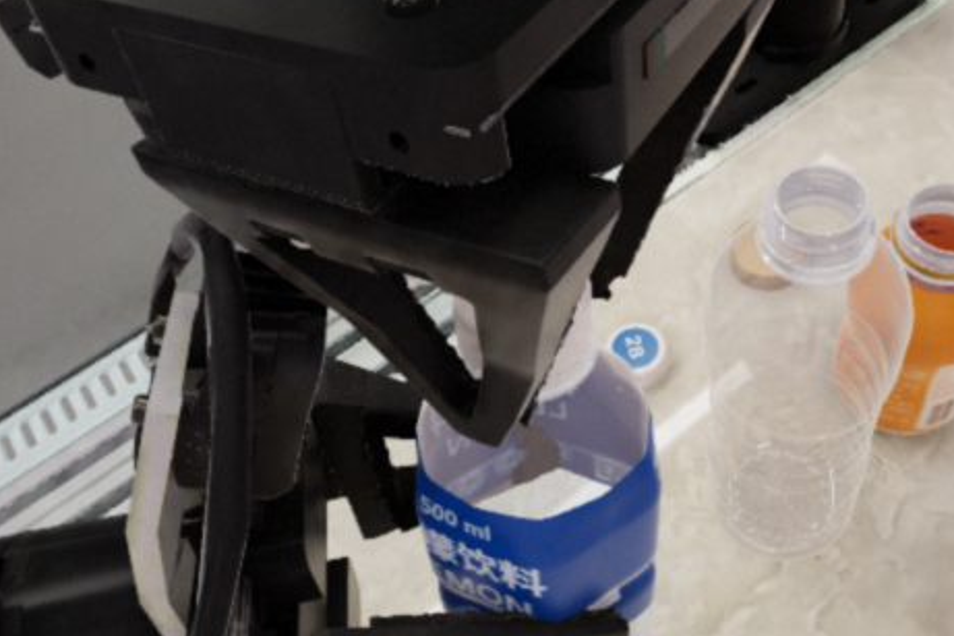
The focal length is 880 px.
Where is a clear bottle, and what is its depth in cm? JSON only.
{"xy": [839, 322], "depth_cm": 23.5}
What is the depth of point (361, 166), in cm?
9.5
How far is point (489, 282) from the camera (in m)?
0.111
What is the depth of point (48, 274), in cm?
51.2
